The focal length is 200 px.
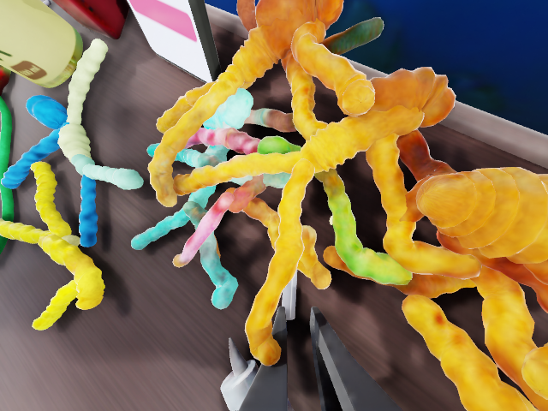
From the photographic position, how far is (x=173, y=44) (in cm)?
13.2

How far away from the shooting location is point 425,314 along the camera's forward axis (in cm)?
7.6

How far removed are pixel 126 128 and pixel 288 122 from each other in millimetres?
139

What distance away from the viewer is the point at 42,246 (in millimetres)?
136

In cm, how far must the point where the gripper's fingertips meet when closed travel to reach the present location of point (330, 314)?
1.8

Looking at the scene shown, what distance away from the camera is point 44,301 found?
0.155 metres

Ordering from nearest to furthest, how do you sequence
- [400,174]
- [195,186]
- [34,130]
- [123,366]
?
[400,174] < [195,186] < [123,366] < [34,130]

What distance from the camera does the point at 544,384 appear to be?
0.156 feet

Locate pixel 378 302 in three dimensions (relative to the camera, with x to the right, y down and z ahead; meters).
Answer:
(0.055, 0.051, 0.104)

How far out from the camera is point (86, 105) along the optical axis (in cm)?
17.4

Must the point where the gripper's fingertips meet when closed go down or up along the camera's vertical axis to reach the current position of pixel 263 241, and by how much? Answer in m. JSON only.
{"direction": "up", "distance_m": 0.036}

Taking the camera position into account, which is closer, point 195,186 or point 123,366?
point 195,186

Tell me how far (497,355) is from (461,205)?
1.89 inches

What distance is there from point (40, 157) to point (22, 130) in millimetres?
61

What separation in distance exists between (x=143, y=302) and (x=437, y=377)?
0.172m

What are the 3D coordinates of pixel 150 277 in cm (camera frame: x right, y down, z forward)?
(-8.5, 5.0, 13.7)

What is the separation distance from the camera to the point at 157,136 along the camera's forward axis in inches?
5.97

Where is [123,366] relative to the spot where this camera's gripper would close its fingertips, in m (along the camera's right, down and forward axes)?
(-0.113, 0.048, 0.025)

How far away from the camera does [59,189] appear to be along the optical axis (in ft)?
0.550

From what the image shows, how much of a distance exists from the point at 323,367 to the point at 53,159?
25.8 centimetres

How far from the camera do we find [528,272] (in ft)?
0.210

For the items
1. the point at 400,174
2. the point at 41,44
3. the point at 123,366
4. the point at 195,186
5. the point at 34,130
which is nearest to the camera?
the point at 400,174

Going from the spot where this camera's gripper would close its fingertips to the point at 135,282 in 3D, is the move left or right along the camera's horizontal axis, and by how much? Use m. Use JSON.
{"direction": "left", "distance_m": 0.109}

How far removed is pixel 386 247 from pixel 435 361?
6.9 cm

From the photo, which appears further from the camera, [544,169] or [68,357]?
[68,357]

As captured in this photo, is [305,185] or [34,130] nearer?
[305,185]

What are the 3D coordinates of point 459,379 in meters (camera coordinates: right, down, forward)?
(0.059, 0.055, 0.063)
